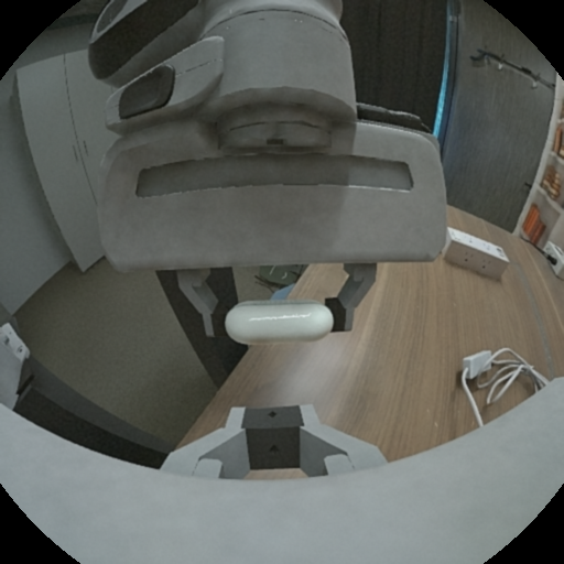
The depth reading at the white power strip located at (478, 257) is 338 millimetres.
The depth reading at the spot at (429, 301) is 307 millimetres.
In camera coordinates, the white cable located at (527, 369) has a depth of 183 millimetres.
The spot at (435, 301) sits 307 millimetres from the camera.
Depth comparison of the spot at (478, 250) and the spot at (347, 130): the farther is the spot at (478, 250).
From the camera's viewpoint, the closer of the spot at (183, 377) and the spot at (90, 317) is the spot at (183, 377).
